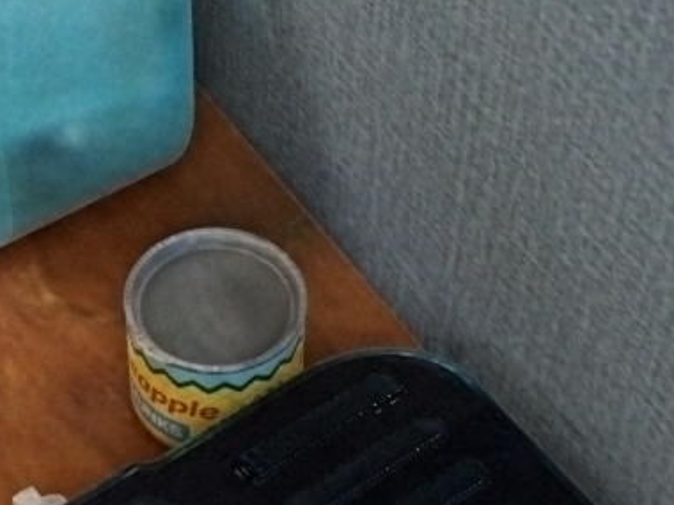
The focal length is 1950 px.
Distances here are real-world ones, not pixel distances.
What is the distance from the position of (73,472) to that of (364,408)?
12.0 centimetres

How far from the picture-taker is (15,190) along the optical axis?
742 mm

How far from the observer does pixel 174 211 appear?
810mm

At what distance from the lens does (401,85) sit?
708 mm

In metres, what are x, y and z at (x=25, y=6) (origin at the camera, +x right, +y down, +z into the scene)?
(-0.111, -0.088, 0.693)

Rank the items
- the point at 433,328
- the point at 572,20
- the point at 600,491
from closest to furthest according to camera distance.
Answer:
the point at 572,20 < the point at 600,491 < the point at 433,328

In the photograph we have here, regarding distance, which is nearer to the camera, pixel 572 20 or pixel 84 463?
pixel 572 20

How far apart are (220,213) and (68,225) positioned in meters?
0.06

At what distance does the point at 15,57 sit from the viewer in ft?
2.29

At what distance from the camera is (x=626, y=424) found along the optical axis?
670 mm

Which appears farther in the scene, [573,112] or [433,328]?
[433,328]

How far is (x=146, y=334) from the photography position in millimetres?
705

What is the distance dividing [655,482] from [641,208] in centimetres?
11.5

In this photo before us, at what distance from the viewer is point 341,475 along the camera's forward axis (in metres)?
0.67

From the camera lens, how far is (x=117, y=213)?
80.8 cm

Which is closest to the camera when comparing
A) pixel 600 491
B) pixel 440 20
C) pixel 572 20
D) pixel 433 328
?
pixel 572 20

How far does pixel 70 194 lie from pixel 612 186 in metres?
0.24

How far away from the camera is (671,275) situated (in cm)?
60.6

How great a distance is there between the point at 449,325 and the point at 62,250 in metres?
0.16

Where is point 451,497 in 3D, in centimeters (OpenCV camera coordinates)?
(3.9, 8.3, 66.3)

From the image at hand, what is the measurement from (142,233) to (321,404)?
0.498 feet

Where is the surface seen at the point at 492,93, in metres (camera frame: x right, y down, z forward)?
(0.052, -0.053, 0.654)
